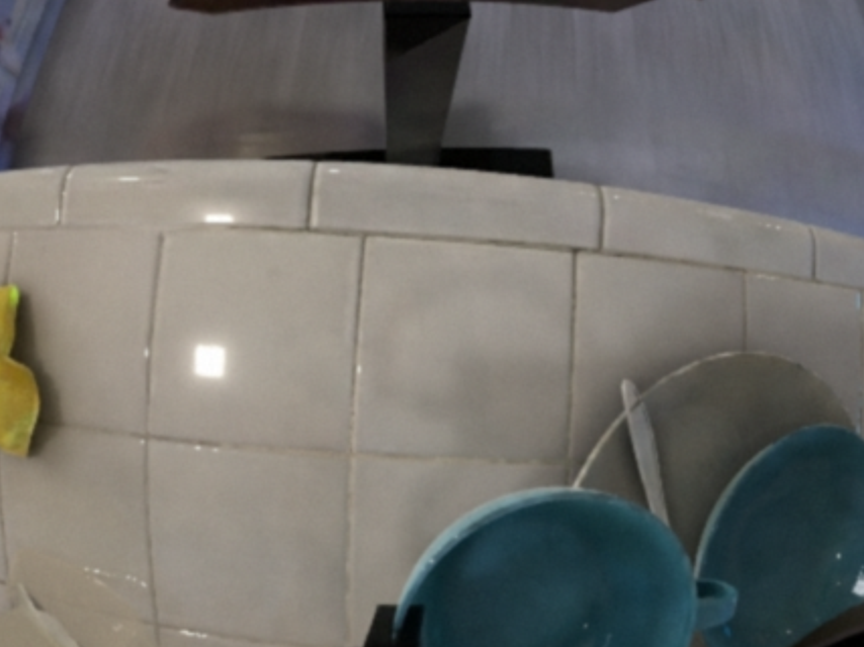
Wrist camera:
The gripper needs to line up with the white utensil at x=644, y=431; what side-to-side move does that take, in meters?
Close to 0.109 m right.
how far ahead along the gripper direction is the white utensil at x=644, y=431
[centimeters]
Around 8.7 cm forward.
